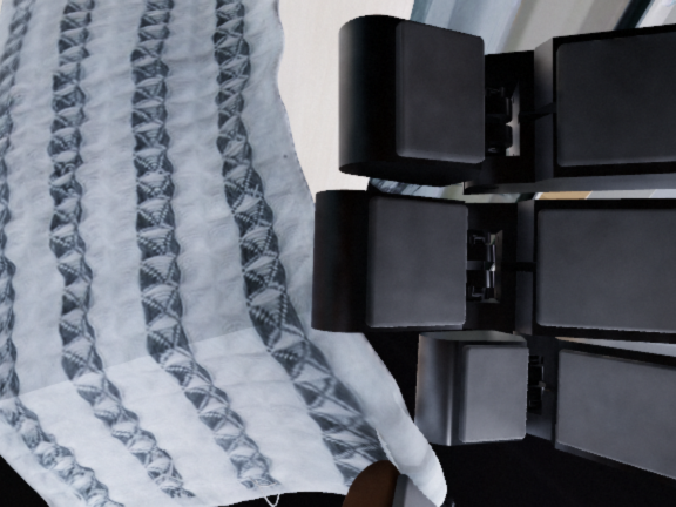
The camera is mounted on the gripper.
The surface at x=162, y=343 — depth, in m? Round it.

0.13 meters

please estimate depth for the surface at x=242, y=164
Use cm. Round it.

14 centimeters

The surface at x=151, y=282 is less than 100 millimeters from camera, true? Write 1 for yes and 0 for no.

0

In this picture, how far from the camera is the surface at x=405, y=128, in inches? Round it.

3 inches

